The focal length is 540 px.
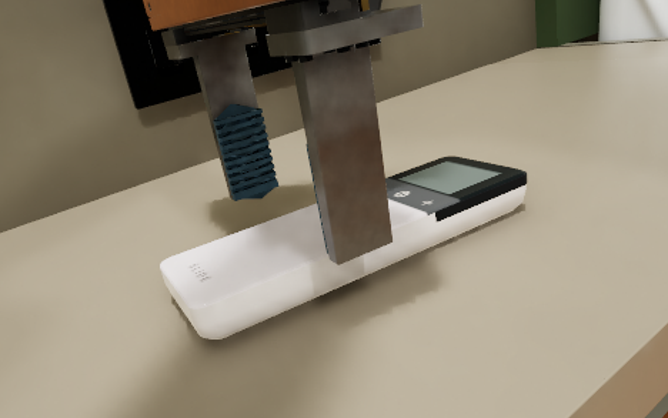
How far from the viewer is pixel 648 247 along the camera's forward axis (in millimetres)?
215

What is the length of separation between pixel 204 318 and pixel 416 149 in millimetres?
245

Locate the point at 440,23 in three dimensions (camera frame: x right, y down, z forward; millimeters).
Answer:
(119, -210, 623)

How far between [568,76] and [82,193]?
1.495 ft

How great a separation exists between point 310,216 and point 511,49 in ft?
1.83

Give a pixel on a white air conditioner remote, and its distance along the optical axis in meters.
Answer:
[210,291], 0.197 meters

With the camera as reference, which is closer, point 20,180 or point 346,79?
point 346,79

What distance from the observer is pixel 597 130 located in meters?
0.36

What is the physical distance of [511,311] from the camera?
189 mm

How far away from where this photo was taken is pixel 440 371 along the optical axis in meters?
0.17

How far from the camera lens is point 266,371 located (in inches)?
7.04

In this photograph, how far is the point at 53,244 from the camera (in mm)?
337

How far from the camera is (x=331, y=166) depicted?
0.561ft

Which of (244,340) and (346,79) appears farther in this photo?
(244,340)

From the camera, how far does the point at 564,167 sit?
31.0 centimetres

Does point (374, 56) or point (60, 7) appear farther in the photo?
point (374, 56)

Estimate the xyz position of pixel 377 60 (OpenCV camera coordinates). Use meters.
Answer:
(0.045, -0.156, 0.575)

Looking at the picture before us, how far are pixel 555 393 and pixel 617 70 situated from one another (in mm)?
458
